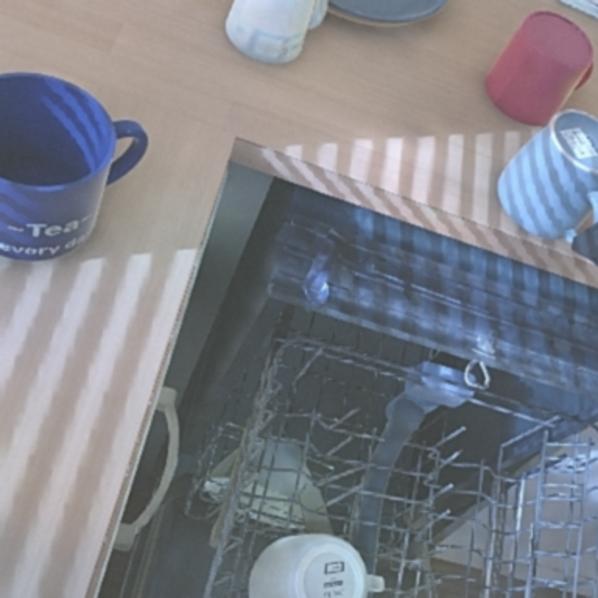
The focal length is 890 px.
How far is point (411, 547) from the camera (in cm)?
135.0
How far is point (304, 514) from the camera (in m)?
1.06
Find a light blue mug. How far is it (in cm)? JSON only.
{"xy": [545, 192], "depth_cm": 79.8}
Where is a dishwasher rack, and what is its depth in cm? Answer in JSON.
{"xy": [418, 391], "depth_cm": 96.2}
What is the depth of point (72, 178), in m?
0.66
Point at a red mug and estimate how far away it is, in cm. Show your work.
Position in the image: (556, 69)
Edges: (509, 117), (574, 22)
Size in pixels = √((574 - 509)² + (117 - 22)²) = 115 px
Real size ≈ 11.5 cm
Distance from the camera = focal length × real size / size in pixels = 890 × 11.5 / 115 = 89.0 cm
